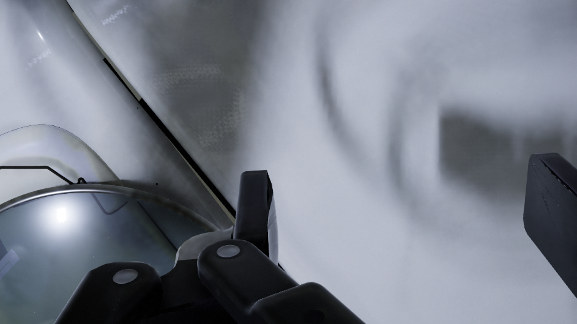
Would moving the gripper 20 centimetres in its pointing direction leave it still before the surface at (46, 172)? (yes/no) no
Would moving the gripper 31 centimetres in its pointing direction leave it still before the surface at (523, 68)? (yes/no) no
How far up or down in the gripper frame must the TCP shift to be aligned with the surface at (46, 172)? down: 0.058 metres
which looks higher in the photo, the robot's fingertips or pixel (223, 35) pixel (223, 35)
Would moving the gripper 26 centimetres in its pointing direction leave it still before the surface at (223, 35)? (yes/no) no
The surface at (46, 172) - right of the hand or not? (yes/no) no
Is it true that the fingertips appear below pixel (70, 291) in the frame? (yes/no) no
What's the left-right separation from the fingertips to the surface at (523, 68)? right: 0.095 metres
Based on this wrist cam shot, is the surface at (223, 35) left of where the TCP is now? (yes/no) yes
